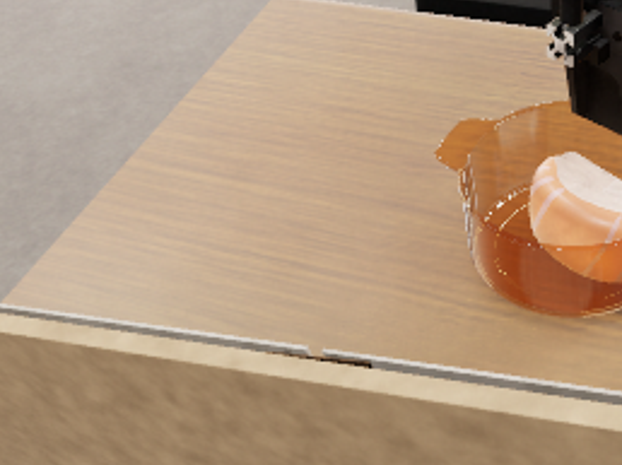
Is the point at 353,63 nearer to the camera than the point at 109,275, or the other way round? Use a full sentence.
Answer:
Measured from the camera, the closer of the point at 109,275 and the point at 353,63 is the point at 109,275.
Is the point at 268,434 nearer to the camera than the point at 338,198, or the other way round? Use a full sentence.
Answer:
Measured from the camera, the closer of the point at 338,198 and the point at 268,434 is the point at 268,434.
Is the point at 307,131 nearer to the camera than the point at 225,369, or the other way round? Use a full sentence.
Answer:
Measured from the camera, the closer of the point at 225,369 and the point at 307,131 is the point at 225,369.
For the log: distance between the point at 307,131 and the point at 109,275? [cm] Use a full sentence.
Answer:
The actual distance between the point at 307,131 and the point at 109,275 is close to 11.4 cm.
I'd like the distance from the camera to the point at 232,210. [cm] Use a full sentence.
Answer:
The camera sees the point at 232,210 at a depth of 43.6 cm.
